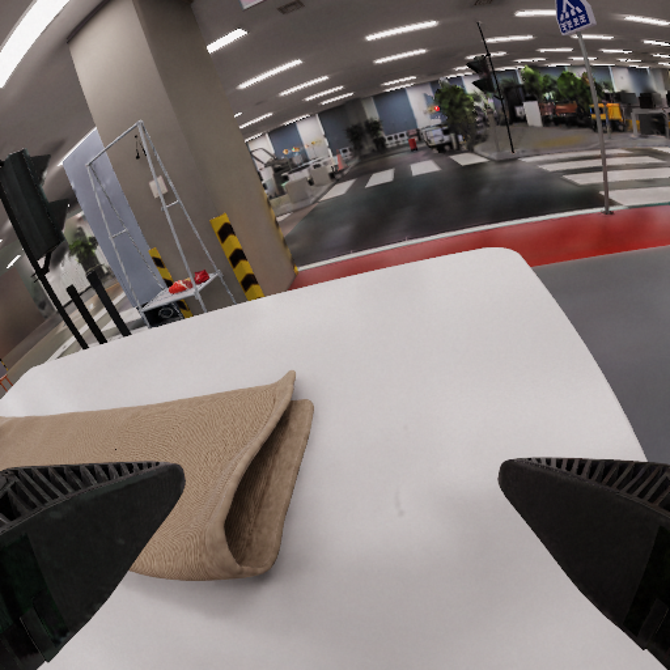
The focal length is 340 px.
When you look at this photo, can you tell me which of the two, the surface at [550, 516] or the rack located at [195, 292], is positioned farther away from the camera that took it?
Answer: rack located at [195, 292]
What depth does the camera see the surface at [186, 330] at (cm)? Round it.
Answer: 46
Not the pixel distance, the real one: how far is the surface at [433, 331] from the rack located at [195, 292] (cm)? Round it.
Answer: 189
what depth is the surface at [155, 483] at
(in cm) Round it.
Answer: 8
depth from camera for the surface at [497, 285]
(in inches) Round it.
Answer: 12
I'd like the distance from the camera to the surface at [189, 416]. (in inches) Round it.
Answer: 10
